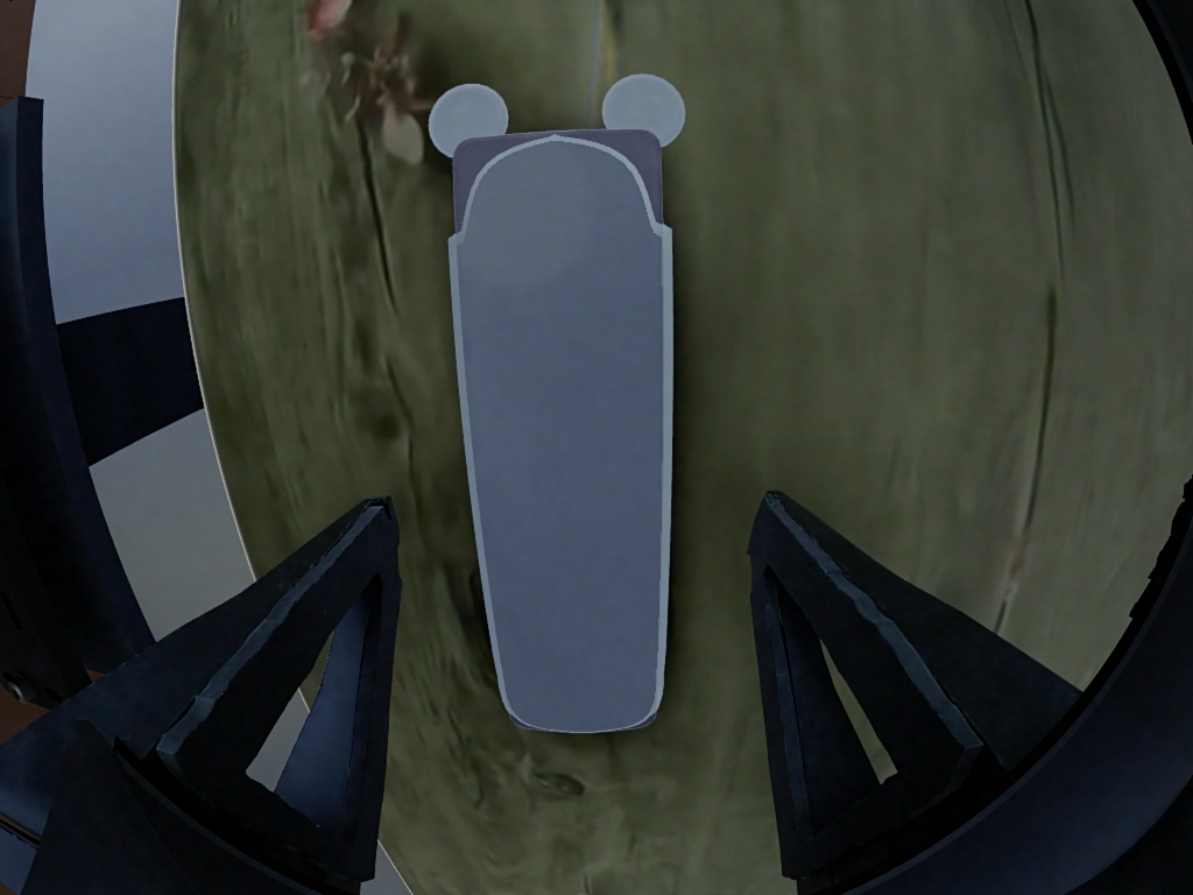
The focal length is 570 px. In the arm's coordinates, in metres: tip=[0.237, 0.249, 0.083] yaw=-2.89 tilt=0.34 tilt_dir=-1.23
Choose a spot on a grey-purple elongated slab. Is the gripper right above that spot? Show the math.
Grey-purple elongated slab: at (565, 259)
Going straight down, the gripper lands at: (577, 476)
Gap right in the picture ≈ -0.002 m
Gap up in the picture ≈ 0.046 m
Picture right, in the arm's axes = (cos(yaw), sin(yaw)) = (cos(-2.89), sin(-2.89)) = (-0.969, -0.249)
Picture up, in the arm's axes = (-sin(yaw), cos(yaw)) = (0.249, -0.969)
Move = gap right × picture right + gap up × picture up = -0.002 × (-0.969, -0.249) + 0.046 × (0.249, -0.969) = (0.013, -0.044) m
New position = tip + move = (0.237, 0.249) + (0.013, -0.044) = (0.250, 0.205) m
Length of the move = √(0.013² + (-0.044)²) = 0.046 m
Lined up (within 0.02 m)? 0.046 ≥ 0.02, so no
